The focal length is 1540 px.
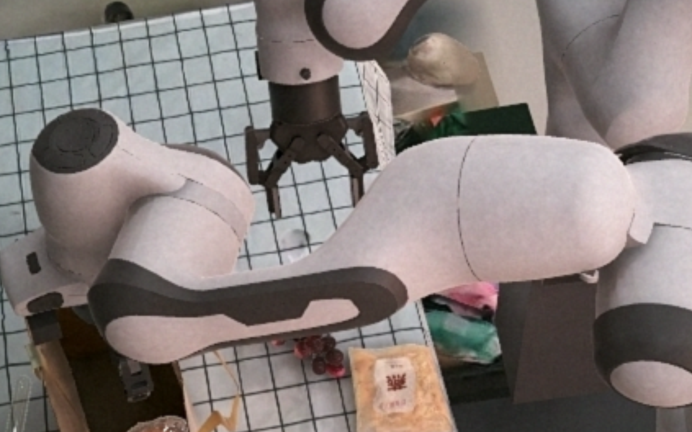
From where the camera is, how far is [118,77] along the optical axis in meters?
2.107

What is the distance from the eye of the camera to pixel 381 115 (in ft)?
7.434

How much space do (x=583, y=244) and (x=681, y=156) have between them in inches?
4.87

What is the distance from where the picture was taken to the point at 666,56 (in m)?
1.582

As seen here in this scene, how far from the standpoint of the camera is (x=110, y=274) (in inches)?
46.53

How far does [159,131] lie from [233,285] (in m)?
0.932

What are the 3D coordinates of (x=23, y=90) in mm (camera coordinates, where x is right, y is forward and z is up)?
(-437, 2098, 169)

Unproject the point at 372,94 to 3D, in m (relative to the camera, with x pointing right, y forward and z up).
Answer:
(0.038, 2.258, 0.179)

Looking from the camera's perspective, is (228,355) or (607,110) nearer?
(607,110)

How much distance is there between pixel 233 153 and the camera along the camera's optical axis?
2.032m

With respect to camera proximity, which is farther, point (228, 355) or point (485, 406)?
point (485, 406)

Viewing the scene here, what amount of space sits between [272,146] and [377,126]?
24.3 centimetres

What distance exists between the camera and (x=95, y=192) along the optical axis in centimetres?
121.2

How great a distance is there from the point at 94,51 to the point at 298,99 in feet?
2.051

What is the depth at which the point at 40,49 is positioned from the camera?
213.8 cm

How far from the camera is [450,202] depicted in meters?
1.102

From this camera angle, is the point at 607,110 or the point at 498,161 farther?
the point at 607,110
